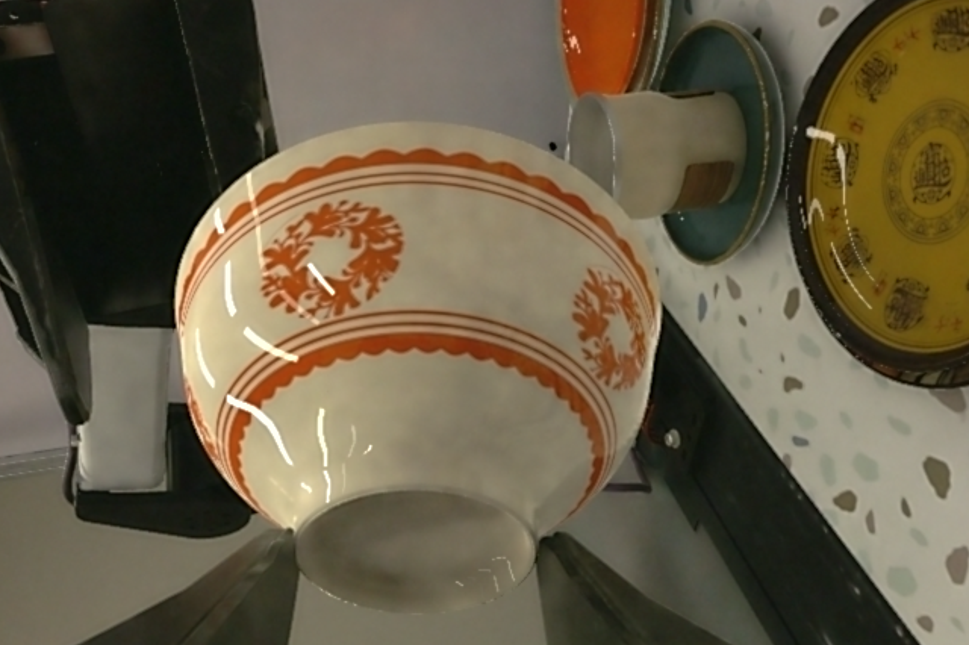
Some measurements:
Q: The white bowl: how wide?
A) 45 mm B) 97 mm C) 211 mm
A: B
Q: For this photo, is the white bowl or the dark teal plate at (742, 77) closer to the camera?
A) the dark teal plate B) the white bowl
A: B
Q: How distant is the white bowl at (477, 353) from the dark teal plate at (742, 77)?
A) 380 mm B) 178 mm
A: A
